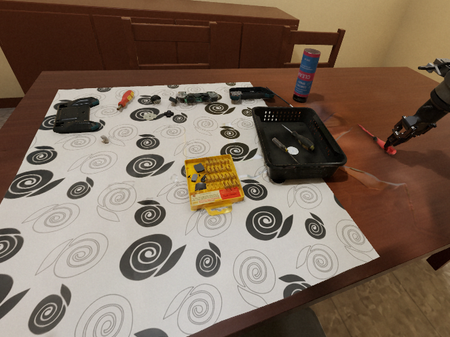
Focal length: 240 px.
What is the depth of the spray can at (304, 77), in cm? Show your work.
Real span ~ 18.2 cm
Edges: (297, 102), (313, 48)
Span in pixels = sqrt((313 - 297)**2 + (102 - 48)**2) = 56 px
Distance from the camera = focal length * real span / span in pixels = 240 * 18.2 / 56 = 78.0 cm
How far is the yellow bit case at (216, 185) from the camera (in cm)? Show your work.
Real span ~ 10.7 cm
Edges: (188, 189), (240, 182)
Span in pixels = sqrt((240 - 188)**2 + (189 - 182)**2) = 52 px
Distance from the camera = focal length * real span / span in pixels = 240 * 10.7 / 52 = 49.4 cm
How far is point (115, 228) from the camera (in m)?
0.407
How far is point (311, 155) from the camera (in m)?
0.623
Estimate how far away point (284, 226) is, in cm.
45.4
